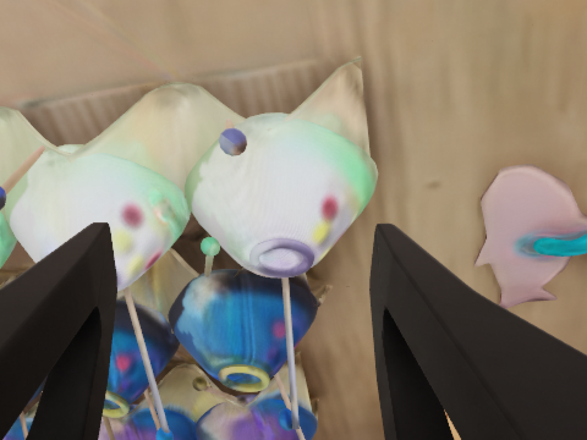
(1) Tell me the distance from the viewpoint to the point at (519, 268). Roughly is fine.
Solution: 27 cm.
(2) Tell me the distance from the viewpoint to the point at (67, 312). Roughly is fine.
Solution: 11 cm.
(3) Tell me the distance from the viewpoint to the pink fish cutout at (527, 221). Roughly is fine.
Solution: 25 cm.
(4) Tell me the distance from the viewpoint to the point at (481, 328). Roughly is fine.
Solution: 9 cm.
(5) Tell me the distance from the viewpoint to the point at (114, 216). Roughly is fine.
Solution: 19 cm.
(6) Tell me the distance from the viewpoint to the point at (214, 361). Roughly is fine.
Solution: 24 cm.
